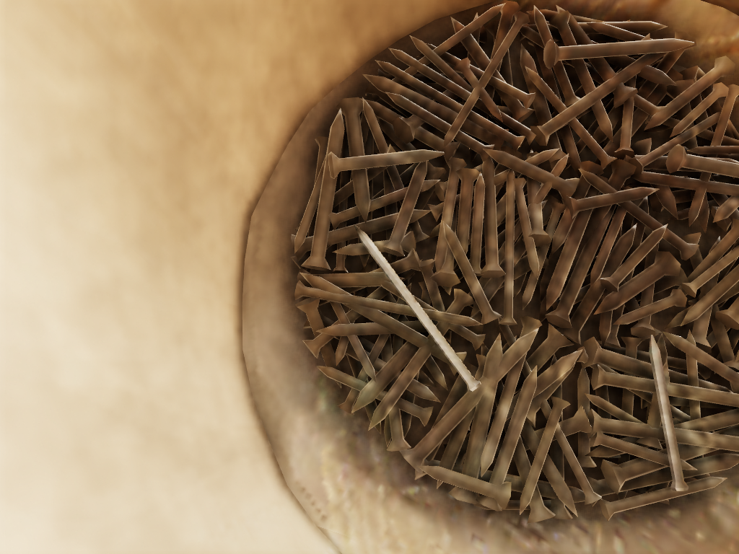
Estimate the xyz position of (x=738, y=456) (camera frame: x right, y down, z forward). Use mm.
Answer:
(86, 42, 139)

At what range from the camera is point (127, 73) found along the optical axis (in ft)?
0.37

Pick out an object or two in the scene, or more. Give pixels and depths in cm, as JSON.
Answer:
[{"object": "bright nail", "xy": [660, 382], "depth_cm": 13.7}]

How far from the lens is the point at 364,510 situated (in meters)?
0.14

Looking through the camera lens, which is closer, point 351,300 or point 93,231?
point 93,231

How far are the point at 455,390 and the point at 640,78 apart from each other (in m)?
0.10

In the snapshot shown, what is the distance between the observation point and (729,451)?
0.486 ft

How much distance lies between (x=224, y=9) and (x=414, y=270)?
75mm

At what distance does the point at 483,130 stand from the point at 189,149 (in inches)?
2.97

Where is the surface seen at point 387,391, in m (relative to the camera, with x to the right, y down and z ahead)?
(0.005, 0.028, 0.146)

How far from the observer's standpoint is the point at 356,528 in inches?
5.47

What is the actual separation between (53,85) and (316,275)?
0.240ft

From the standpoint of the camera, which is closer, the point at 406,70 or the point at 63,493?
the point at 63,493

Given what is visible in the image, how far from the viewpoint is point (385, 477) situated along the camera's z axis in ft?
0.48

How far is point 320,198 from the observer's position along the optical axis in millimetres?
153

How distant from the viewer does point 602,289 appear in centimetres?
14.9

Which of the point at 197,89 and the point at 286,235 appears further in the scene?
the point at 286,235

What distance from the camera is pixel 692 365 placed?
142 mm
